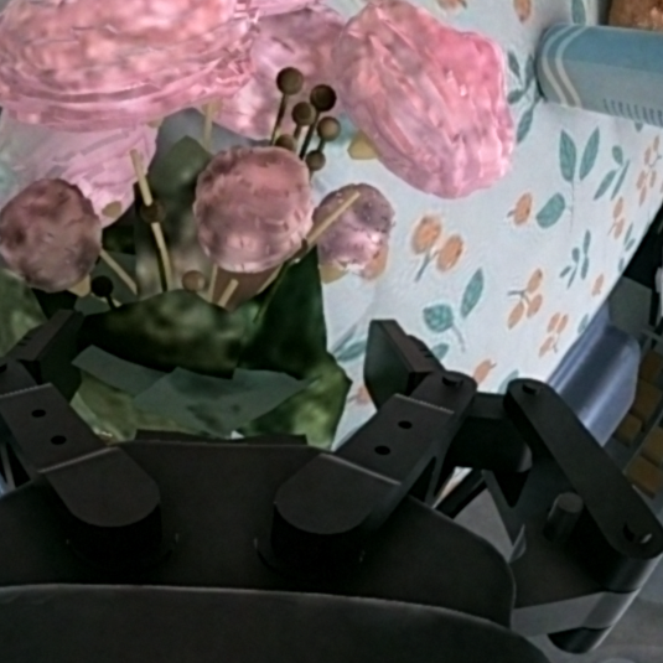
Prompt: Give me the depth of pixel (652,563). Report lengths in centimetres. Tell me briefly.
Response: The distance from the camera to pixel (652,563) is 6 cm.

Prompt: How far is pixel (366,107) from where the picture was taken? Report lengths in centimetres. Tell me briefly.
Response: The range from the camera to pixel (366,107) is 11 cm.

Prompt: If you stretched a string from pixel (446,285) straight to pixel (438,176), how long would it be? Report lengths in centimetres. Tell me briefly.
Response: The distance separating pixel (446,285) and pixel (438,176) is roughly 21 cm.

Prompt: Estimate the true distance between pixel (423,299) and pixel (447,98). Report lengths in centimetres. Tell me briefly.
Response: As the crow flies, pixel (423,299) to pixel (447,98) is 22 cm.

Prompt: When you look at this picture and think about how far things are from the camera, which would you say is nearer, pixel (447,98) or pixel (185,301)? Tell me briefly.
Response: Between pixel (447,98) and pixel (185,301), the lens is nearest to pixel (447,98).

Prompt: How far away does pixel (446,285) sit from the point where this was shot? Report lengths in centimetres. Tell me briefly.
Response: The estimated depth of pixel (446,285) from the camera is 32 cm.

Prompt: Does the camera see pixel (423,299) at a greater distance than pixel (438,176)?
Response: Yep

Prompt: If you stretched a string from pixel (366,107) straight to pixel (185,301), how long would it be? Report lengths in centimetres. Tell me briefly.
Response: The Euclidean distance from pixel (366,107) to pixel (185,301) measures 7 cm.

